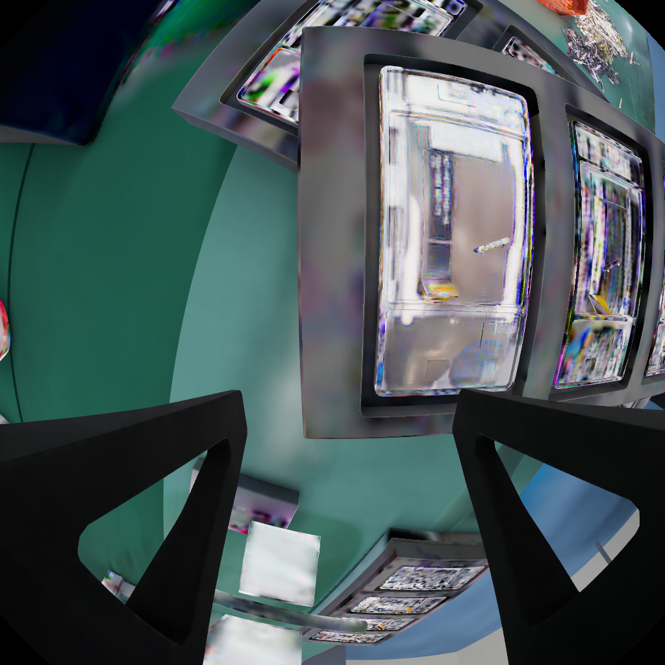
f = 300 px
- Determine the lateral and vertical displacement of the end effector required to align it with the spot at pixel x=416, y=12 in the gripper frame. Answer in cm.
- Right 4.6 cm, up 19.9 cm.
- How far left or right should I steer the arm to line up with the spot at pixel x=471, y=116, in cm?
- Right 5.7 cm.
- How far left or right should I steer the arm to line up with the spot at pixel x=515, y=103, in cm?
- Right 8.3 cm.
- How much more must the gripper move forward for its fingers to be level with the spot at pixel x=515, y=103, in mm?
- 56 mm.
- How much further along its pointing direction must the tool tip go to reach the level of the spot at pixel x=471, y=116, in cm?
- 5.6 cm.
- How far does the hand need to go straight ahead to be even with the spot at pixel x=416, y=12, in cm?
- 8.7 cm.
